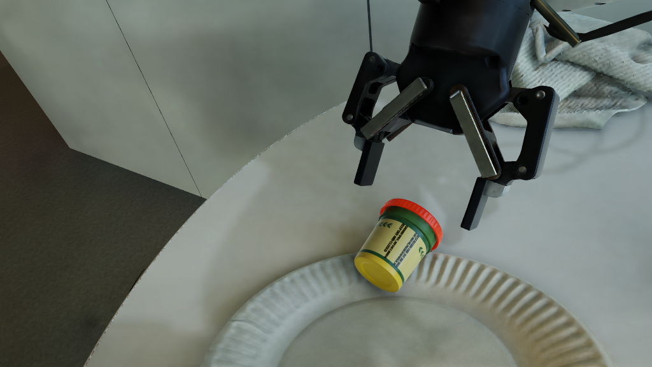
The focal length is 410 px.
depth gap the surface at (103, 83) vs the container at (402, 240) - 149.6 centimetres
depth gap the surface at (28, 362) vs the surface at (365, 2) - 59.7 centimetres
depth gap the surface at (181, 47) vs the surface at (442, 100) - 107.0 centimetres
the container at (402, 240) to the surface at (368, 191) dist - 10.7 centimetres
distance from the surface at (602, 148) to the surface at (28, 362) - 190.7 centimetres
